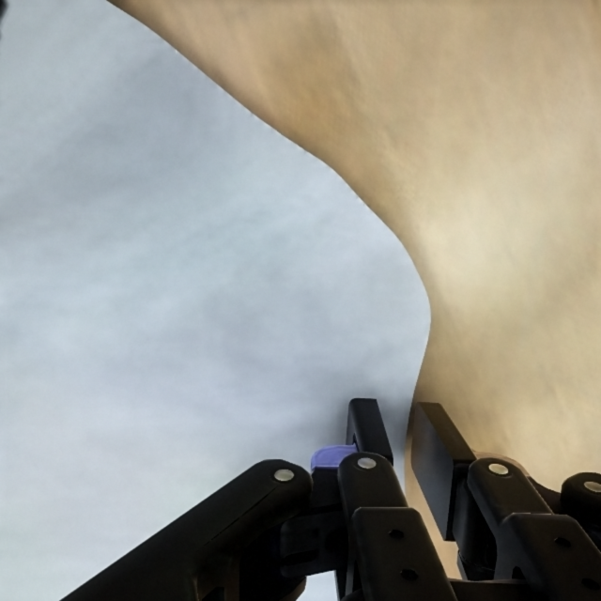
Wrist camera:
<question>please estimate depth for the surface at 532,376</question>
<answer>0.164m</answer>
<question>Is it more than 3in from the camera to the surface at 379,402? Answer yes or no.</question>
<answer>Yes</answer>
